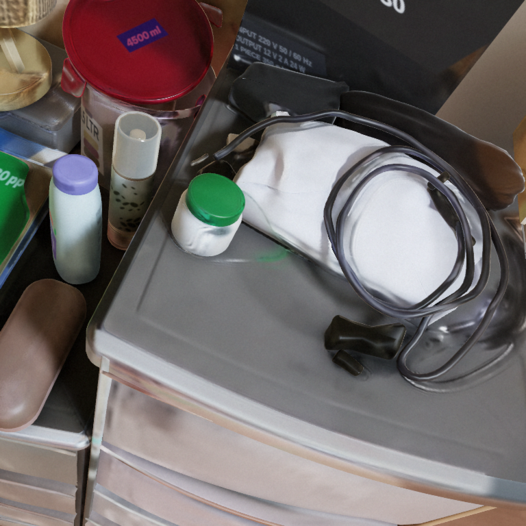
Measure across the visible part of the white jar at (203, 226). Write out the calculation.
Actual size ≈ 4.8 cm
Opposite edges: (174, 213), (231, 240)
Apparent size = sqrt((231 - 174)^2 + (240 - 213)^2) = 63 px
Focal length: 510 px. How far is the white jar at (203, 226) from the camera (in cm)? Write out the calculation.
Distance = focal length * actual size / apparent size = 510 * 4.8 / 63 = 38.9 cm
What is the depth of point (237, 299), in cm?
38.9
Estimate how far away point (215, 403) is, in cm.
34.6
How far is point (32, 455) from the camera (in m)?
0.579
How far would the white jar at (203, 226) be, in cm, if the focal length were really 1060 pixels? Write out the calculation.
Distance = focal length * actual size / apparent size = 1060 * 4.8 / 63 = 80.8 cm
